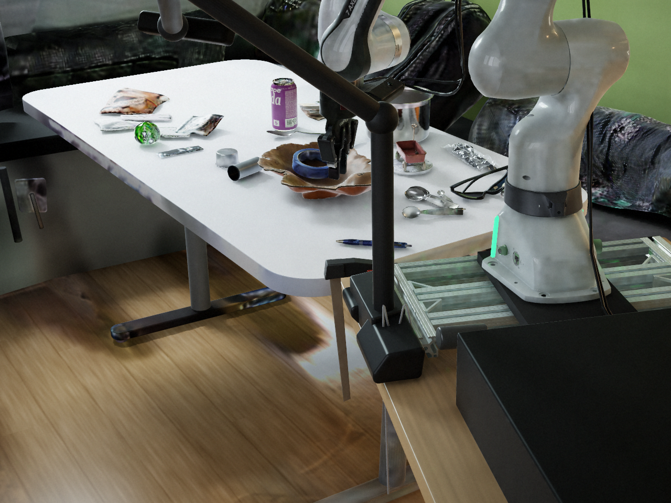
What's the range from the camera to the white brown angular fragment at pixel [197, 128] (m)? About 2.52 metres.
Distance of the white brown angular fragment at pixel [197, 128] relative to the green ball at pixel [151, 132] (m)? About 0.13 metres.
Nearer to camera: pixel [322, 349], or the purple soda can at pixel [279, 86]? The purple soda can at pixel [279, 86].
From the camera, how far is the spoons at pixel [413, 192] (m)? About 2.11 metres.
Hey, which is nearer the camera, the green ball at pixel [151, 132] or pixel [418, 197]? Pixel [418, 197].
Quick check: how far is pixel [500, 270] from the silver cylinder at pixel [233, 174] (m)? About 0.82 metres.
Say how far pixel [333, 334] is from the spoons at pixel [413, 192]. Report lengths in m. About 1.07 metres.
the depth at the silver cylinder at pixel [233, 174] (m)? About 2.23 metres.
